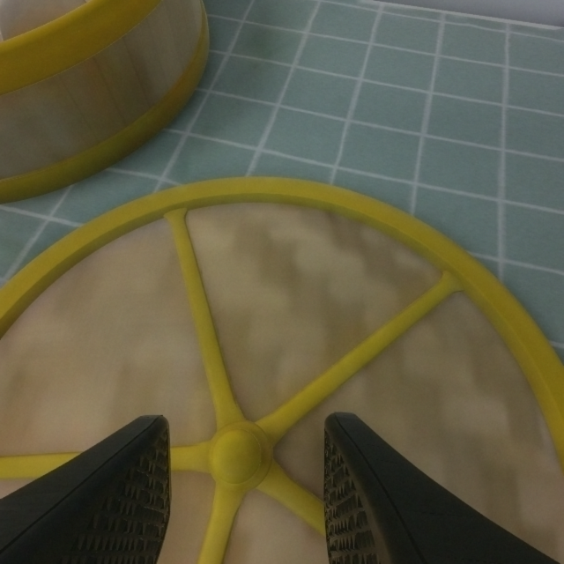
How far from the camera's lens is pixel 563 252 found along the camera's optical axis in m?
0.182

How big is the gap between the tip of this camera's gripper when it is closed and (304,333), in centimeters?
5.9

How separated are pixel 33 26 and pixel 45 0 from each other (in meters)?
0.016

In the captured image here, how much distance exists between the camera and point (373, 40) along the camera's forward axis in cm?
25.5

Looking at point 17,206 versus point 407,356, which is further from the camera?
point 17,206

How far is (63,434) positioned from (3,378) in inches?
1.59

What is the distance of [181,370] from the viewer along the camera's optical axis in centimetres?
12.2

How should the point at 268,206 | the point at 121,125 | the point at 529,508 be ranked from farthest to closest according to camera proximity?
the point at 121,125 → the point at 268,206 → the point at 529,508

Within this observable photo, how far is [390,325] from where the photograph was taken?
13.4 cm

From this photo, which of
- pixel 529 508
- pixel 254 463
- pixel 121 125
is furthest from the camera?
pixel 121 125

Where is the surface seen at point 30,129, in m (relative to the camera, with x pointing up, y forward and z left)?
(0.072, 0.168, 0.119)

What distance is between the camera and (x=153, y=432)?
64 mm

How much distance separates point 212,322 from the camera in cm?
13.0

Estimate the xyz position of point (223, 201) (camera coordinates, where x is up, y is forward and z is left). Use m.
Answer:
(0.040, 0.176, 0.029)

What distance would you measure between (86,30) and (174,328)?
0.135m

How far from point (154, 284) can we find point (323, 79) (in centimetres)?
18.3

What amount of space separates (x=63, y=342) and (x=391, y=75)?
0.818 feet

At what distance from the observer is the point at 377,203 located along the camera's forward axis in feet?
0.570

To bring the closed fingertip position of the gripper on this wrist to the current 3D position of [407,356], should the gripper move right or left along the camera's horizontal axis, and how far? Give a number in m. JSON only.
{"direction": "right", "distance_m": 0.054}

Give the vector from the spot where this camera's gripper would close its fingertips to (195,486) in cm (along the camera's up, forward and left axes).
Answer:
(-2.4, 2.9, 1.8)

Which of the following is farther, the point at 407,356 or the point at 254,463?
the point at 407,356

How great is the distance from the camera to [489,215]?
193mm

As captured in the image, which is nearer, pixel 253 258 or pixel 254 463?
pixel 254 463

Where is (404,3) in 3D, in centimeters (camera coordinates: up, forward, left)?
(21.6, 27.7, -9.6)

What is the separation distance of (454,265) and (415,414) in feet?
0.234

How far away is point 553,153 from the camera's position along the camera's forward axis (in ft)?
0.692

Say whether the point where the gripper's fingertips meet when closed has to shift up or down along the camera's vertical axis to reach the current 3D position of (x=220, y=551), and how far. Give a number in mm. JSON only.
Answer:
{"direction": "down", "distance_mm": 37}
